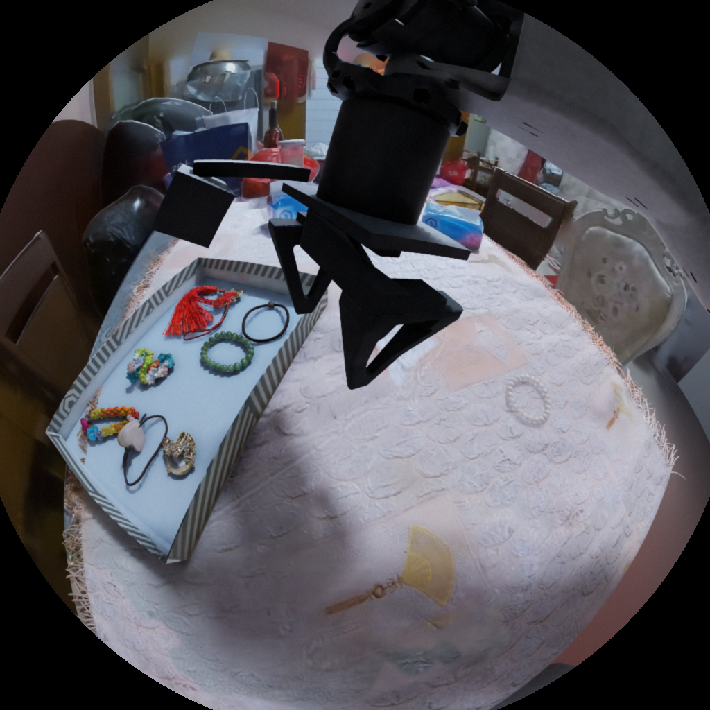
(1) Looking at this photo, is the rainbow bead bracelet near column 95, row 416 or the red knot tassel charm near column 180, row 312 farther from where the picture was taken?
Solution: red knot tassel charm
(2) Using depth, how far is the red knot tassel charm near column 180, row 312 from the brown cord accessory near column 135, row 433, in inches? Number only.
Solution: 6.7
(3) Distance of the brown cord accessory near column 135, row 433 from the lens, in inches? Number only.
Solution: 7.1
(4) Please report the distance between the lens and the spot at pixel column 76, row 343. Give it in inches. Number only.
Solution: 18.8
